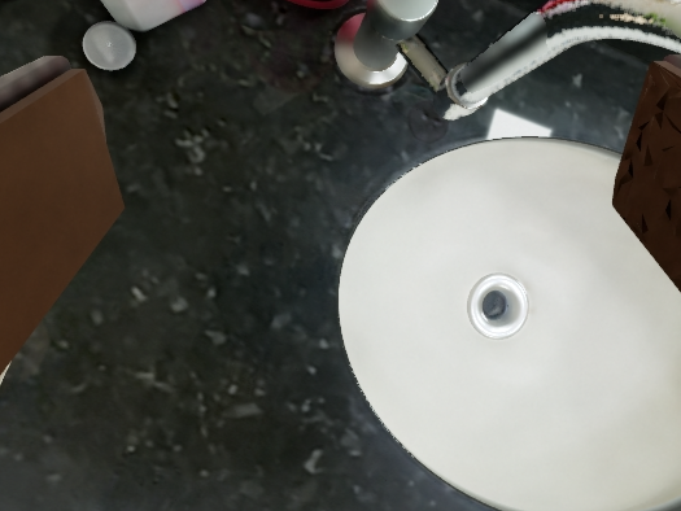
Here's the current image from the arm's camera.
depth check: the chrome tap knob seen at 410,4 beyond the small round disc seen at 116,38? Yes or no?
no
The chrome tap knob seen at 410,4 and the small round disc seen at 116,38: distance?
around 16.8cm
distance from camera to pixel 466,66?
around 24.1cm
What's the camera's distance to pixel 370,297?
around 43.3cm
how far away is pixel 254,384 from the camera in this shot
around 31.9cm
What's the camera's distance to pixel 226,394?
around 31.7cm
